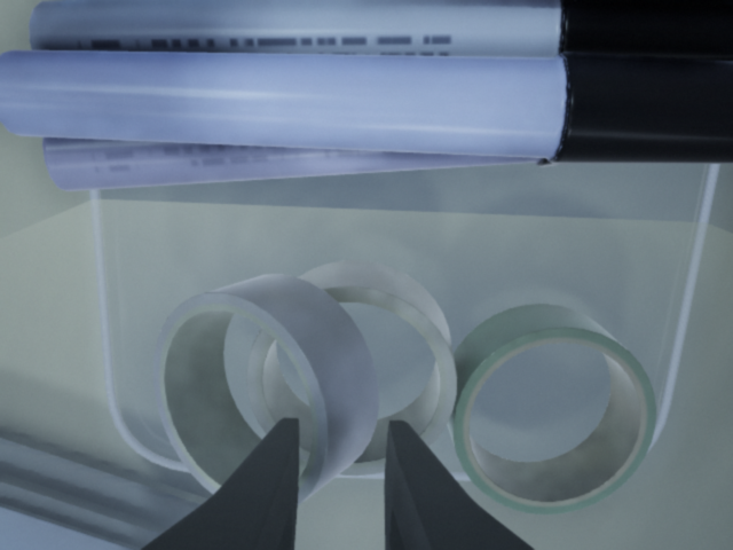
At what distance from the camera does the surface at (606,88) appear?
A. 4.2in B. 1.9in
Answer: A. 4.2in
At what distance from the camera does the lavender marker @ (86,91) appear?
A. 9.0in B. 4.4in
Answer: B. 4.4in
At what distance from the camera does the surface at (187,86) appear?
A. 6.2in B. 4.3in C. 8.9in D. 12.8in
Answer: B. 4.3in
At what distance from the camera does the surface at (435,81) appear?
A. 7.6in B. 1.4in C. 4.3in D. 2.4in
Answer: C. 4.3in
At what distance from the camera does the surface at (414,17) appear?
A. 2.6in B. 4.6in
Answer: B. 4.6in
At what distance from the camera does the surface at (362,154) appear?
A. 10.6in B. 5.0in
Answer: B. 5.0in
